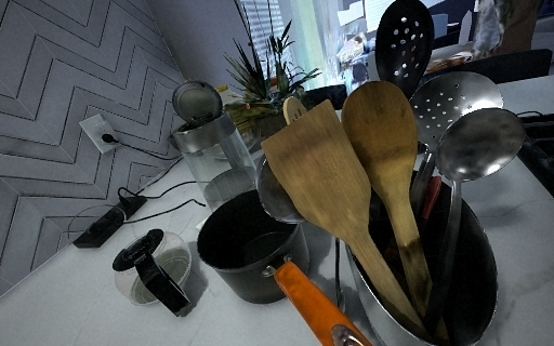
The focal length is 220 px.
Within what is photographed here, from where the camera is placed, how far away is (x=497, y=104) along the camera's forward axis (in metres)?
0.223

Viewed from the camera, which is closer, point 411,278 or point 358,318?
point 411,278

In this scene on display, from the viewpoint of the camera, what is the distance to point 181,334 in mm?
343

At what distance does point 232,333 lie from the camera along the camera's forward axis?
1.055ft

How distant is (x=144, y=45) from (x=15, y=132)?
1.832 ft

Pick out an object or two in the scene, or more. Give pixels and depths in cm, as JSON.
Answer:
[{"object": "steel ladle", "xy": [471, 133], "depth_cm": 19.9}, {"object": "wooden spatula", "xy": [297, 160], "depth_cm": 15.5}, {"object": "black power strip", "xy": [129, 207], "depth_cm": 71.9}, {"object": "potted green plant", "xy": [255, 79], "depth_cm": 72.1}, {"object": "wooden spoon", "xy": [390, 143], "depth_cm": 18.6}, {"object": "glass kettle", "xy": [206, 150], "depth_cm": 44.6}]

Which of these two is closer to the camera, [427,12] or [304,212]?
[304,212]

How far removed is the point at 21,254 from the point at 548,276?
1.089 metres

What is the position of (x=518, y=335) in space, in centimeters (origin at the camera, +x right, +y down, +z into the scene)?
(25.8, 17.4, 23.3)

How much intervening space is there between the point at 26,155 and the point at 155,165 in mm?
377

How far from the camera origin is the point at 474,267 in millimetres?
201

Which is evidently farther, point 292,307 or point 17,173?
point 17,173

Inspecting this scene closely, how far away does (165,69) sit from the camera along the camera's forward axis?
1004mm

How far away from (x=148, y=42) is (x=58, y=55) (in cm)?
34.8

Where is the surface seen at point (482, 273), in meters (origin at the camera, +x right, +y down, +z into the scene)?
(0.173, 0.085, 0.185)

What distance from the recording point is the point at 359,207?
168 mm

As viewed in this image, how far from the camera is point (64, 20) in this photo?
0.696 metres

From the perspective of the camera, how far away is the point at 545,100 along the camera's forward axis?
1.860 ft
